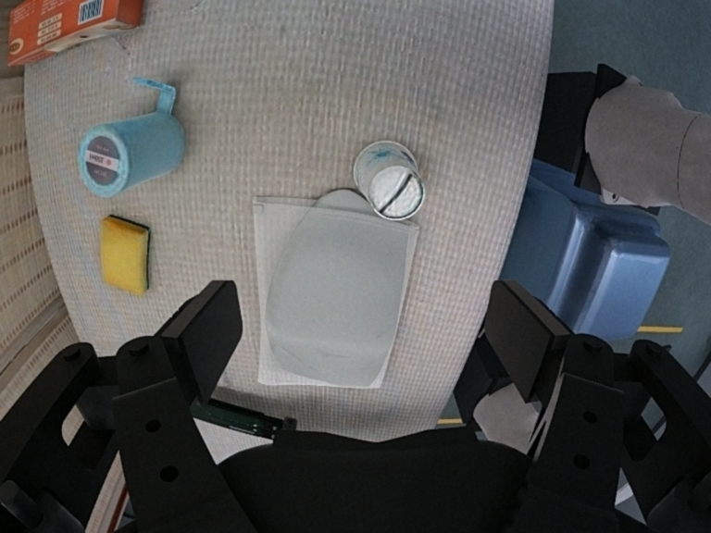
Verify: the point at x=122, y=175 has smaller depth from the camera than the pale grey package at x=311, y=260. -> Yes
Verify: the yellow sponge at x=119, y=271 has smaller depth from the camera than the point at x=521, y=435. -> Yes
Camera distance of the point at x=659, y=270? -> About 38.5 centimetres
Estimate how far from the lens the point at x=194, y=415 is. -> About 46.8 centimetres
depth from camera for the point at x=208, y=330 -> About 7.8 centimetres
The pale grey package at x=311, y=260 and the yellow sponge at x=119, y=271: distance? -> About 27.0 centimetres
